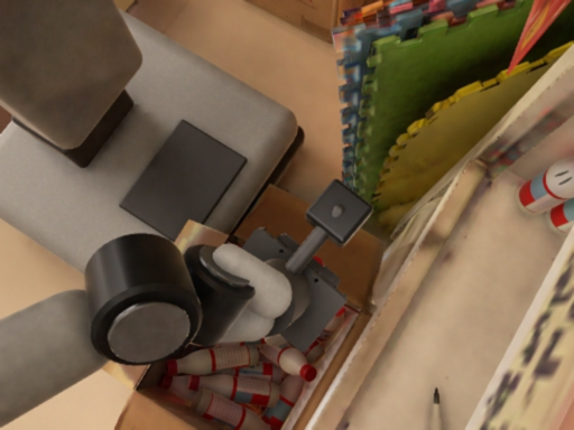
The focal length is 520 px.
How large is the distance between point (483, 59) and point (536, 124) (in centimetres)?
20.3

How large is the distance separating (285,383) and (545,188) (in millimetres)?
550

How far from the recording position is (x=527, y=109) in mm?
482

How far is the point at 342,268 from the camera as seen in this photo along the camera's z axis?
2.571 ft

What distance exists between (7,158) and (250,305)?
77.2 cm

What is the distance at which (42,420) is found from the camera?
3.401 ft

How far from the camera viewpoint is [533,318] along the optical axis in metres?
0.172

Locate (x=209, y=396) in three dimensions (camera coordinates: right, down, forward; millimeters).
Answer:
(-123, 287, 814)

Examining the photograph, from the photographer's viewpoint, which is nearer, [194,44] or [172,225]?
[172,225]

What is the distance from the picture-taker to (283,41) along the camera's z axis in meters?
1.224

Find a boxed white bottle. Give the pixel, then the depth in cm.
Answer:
[248, 393], 85.4 cm

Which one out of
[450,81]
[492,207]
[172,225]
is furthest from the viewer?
[172,225]

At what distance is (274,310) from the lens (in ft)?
1.280

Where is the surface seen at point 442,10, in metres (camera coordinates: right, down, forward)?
(0.176, -0.232, 0.588)

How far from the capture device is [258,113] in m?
0.972

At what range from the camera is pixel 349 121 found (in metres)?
0.761

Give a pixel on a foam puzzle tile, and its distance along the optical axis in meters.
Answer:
(382, 18), 0.577 meters

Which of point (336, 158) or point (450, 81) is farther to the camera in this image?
point (336, 158)

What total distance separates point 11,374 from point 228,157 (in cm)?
68.9
